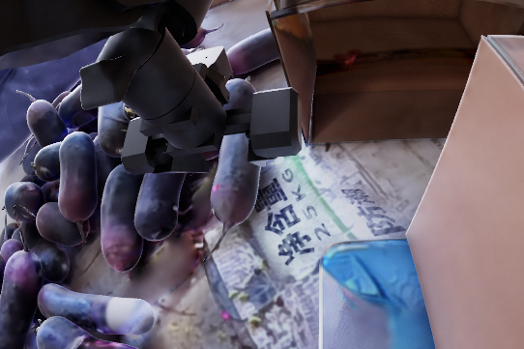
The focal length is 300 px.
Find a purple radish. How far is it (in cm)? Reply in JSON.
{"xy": [236, 178], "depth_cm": 32.5}
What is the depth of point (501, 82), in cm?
6.4
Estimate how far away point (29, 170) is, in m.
0.394
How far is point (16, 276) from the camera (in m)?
0.273
